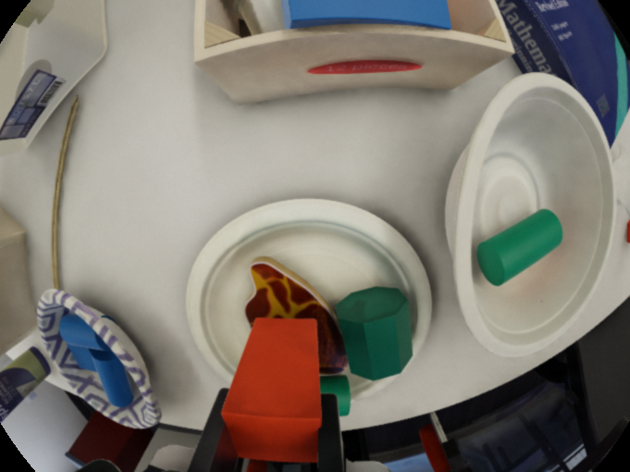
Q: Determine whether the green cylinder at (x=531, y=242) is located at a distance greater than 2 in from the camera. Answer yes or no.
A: Yes
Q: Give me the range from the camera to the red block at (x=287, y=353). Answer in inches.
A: 3.5 in
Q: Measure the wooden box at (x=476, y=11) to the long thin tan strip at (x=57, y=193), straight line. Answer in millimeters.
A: 309 mm
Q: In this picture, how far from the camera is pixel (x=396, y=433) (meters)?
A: 1.201 m
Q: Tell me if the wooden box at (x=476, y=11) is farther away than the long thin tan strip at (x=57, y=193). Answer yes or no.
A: No
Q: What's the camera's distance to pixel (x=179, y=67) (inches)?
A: 4.7 in
